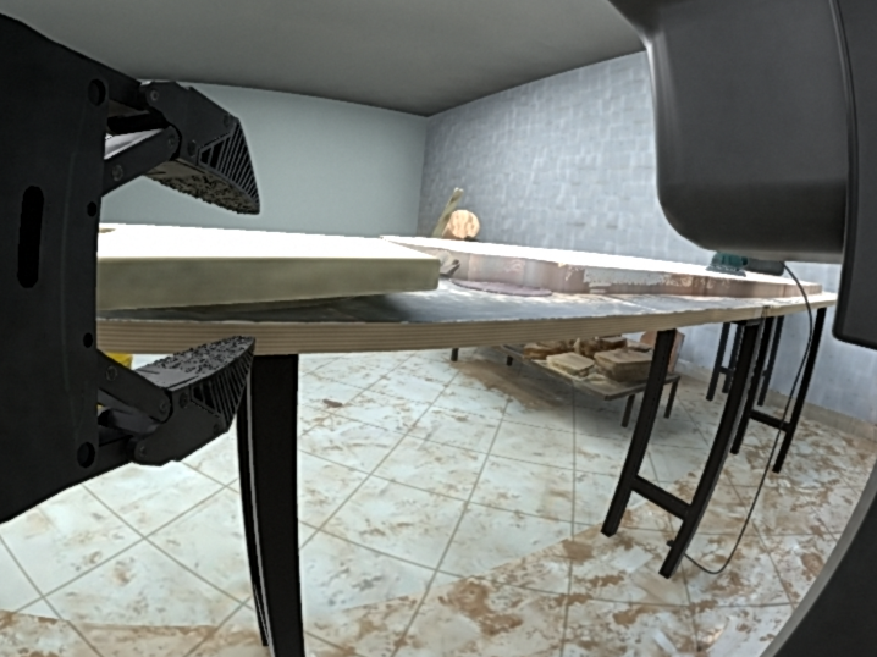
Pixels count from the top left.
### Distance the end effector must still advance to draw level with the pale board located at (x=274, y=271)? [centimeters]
1.1 cm

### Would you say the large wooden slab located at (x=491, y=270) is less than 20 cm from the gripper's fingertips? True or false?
false

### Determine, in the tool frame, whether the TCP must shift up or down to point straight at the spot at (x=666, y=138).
up

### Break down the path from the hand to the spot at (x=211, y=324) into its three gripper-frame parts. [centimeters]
left: 4.7 cm, down: 2.9 cm, forward: 4.0 cm

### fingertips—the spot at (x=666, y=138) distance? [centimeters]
23.4 cm

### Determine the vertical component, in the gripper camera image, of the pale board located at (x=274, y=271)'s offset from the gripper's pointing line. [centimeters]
up: 0.2 cm

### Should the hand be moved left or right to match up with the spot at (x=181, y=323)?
left

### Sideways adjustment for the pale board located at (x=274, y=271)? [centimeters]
right: 0.8 cm

